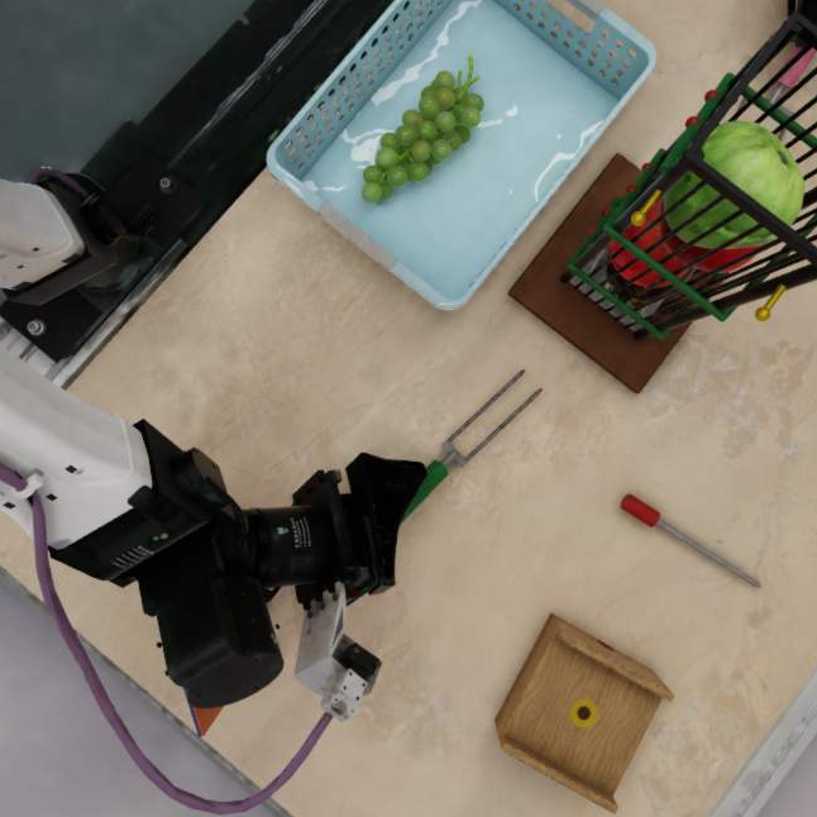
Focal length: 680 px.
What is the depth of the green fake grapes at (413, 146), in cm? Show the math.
True size ≈ 13.9 cm
Edges: (363, 197), (467, 93)
Size in the image = √((467 - 363)² + (197 - 93)²) = 147 px
Distance = focal length × true size / size in the image = 680 × 13.9 / 147 = 64.3 cm
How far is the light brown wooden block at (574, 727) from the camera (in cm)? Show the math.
True size ≈ 11.8 cm
Edges: (547, 776), (618, 650)
Size in the image = √((618 - 547)² + (776 - 650)²) = 145 px
Distance = focal length × true size / size in the image = 680 × 11.8 / 145 = 55.3 cm
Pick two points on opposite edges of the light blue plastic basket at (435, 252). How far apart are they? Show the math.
True size ≈ 21.2 cm
Edges: (366, 33), (558, 188)
Size in the image = √((558 - 366)² + (188 - 33)²) = 247 px
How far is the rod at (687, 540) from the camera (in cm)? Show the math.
True size ≈ 15.5 cm
Edges: (622, 499), (761, 587)
Size in the image = √((761 - 622)² + (587 - 499)²) = 165 px
Distance = focal length × true size / size in the image = 680 × 15.5 / 165 = 63.9 cm
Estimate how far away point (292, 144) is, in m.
0.59
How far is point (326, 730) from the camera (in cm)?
61.4
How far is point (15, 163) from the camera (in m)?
0.64
